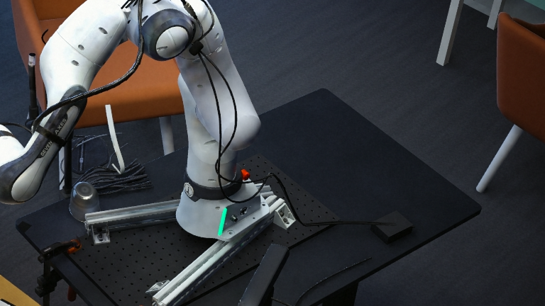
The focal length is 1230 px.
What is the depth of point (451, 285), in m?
3.946
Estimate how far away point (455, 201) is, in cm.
312.4
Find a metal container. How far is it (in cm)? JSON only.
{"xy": [79, 198], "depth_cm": 288.8}
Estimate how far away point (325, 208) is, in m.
3.026
